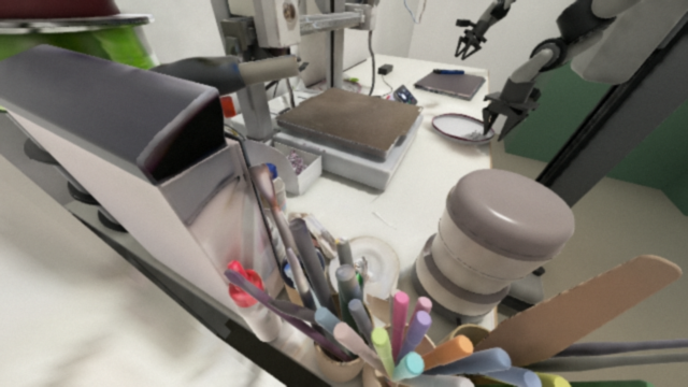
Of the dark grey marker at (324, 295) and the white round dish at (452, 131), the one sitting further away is the white round dish.
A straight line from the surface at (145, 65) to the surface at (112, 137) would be 248 millimetres long.
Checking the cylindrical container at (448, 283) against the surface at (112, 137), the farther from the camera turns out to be the cylindrical container at (448, 283).
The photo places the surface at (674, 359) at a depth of 97 millimetres.
